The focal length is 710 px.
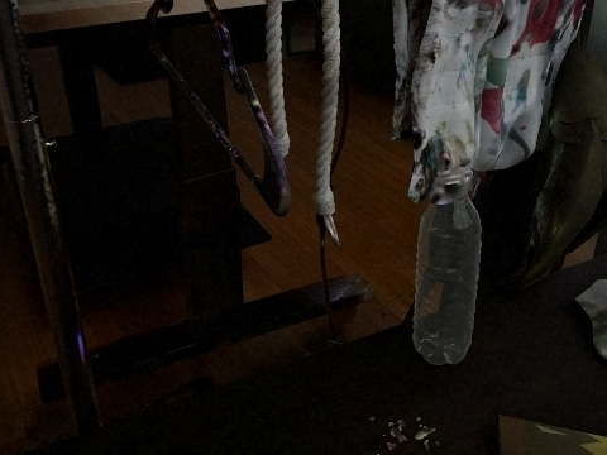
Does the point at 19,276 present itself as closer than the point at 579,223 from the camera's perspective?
No

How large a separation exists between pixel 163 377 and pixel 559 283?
2.699 feet

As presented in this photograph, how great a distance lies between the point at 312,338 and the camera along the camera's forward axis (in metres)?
1.482

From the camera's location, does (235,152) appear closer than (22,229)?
Yes

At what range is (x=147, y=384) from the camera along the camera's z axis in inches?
53.70

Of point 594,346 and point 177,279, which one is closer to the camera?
point 594,346

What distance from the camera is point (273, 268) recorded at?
1.719 meters

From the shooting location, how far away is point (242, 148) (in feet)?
7.787

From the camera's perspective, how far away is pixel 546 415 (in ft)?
2.137

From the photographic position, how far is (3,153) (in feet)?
6.706

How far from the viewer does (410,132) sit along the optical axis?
0.707 m

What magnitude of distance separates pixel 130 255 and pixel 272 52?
98.6 centimetres

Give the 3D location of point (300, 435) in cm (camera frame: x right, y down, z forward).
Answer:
(-0.3, 18.6, 63.5)

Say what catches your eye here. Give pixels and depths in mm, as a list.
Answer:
- clear water bottle [454,245]: 638 mm
- white rope [330,28]: 548 mm
- black hanger [273,180]: 486 mm

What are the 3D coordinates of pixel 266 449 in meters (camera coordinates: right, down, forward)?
(-0.033, 0.194, 0.621)

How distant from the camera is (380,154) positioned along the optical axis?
7.589ft

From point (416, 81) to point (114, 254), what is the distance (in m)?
1.028

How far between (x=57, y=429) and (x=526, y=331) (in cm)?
88.1
